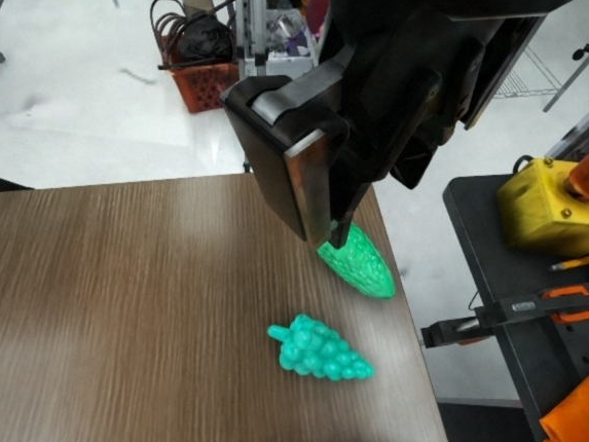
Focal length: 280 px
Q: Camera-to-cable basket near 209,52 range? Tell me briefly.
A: Depth: 123.1 centimetres.
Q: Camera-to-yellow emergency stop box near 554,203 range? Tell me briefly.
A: Depth: 21.8 centimetres.
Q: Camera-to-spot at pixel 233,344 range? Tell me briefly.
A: Depth: 22.8 centimetres.
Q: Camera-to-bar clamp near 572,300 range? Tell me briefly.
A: Depth: 18.9 centimetres.
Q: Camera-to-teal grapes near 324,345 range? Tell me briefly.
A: Depth: 19.3 centimetres.
